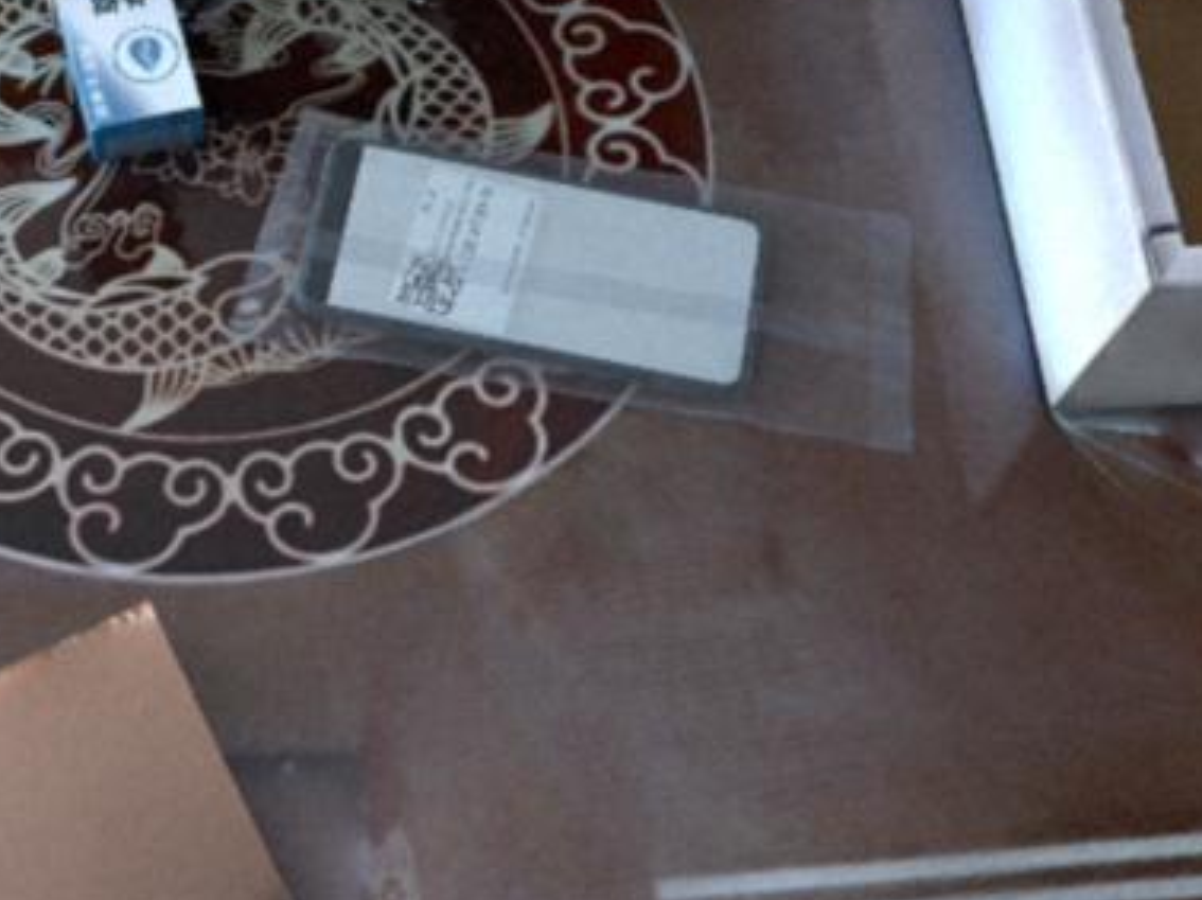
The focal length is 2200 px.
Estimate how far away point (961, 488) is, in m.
0.802
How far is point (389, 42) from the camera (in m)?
0.870
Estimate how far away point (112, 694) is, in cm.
68.1
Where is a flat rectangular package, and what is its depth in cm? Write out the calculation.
Pixel: (809, 351)
Endpoints: (264, 223), (909, 331)
Size in pixels = √((909 − 264)² + (331 − 223)²) = 654 px
Physical size ≈ 24.3 cm
Distance from the camera = focal length × physical size / size in pixels = 2200 × 24.3 / 654 = 81.7 cm
